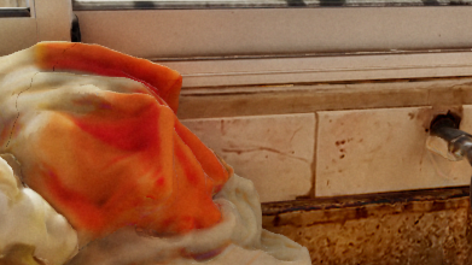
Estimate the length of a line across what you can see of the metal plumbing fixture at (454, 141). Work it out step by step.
Actual size ≈ 3.3 cm
Edge pixels: (448, 160), (458, 130)
Size in pixels = √((458 - 448)² + (160 - 130)²) = 32 px
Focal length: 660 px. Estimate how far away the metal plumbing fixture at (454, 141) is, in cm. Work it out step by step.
Distance from the camera = focal length × actual size / size in pixels = 660 × 3.3 / 32 = 68.1 cm
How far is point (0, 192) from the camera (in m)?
0.431
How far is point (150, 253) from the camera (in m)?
0.501
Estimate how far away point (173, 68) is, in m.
0.635
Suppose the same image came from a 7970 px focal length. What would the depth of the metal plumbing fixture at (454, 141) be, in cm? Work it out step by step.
Distance from the camera = focal length × actual size / size in pixels = 7970 × 3.3 / 32 = 821.9 cm
